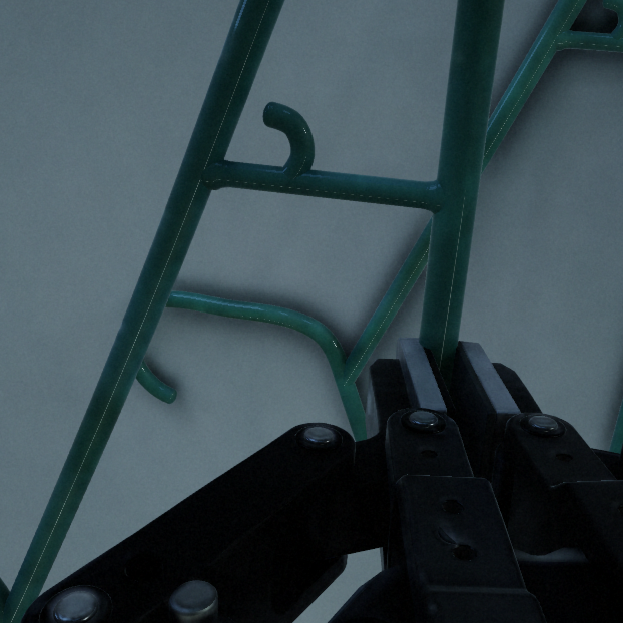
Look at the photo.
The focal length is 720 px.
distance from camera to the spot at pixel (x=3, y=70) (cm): 32.4
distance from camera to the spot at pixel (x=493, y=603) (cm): 7.4
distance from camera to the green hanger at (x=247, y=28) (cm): 13.9
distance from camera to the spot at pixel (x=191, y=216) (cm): 15.9
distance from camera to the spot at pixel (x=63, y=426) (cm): 39.2
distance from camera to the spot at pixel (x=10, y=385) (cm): 39.3
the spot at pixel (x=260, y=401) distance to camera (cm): 34.5
